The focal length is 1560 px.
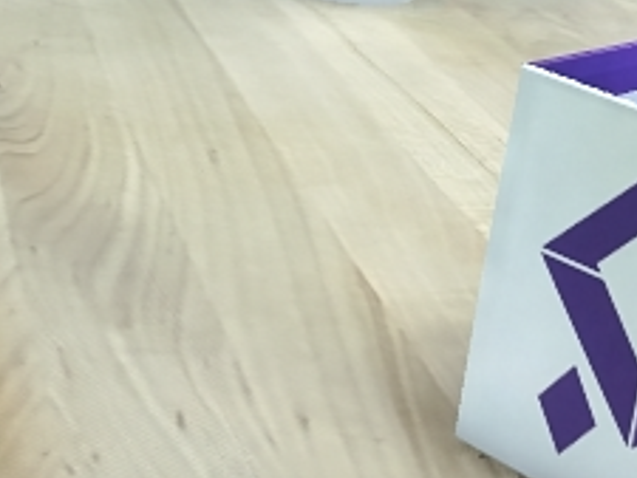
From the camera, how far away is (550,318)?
0.985ft

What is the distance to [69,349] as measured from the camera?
0.345 m

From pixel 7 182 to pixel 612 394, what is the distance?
0.656 feet

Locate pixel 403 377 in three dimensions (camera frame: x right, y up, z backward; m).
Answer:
(0.019, -0.031, -0.350)

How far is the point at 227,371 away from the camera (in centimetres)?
34.3

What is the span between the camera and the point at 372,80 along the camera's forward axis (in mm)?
556

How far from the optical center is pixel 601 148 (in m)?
0.284

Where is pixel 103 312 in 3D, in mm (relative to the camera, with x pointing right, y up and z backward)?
(-50, -17, -363)

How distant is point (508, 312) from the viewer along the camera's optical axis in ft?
1.008

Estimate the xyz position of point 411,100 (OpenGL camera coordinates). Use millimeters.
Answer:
(32, 48, -539)

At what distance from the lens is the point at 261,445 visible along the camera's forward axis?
0.316 metres

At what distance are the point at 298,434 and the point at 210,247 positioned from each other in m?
0.093

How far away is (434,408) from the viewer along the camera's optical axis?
338 mm

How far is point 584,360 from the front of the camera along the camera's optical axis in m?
0.297

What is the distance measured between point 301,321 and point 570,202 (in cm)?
9.8
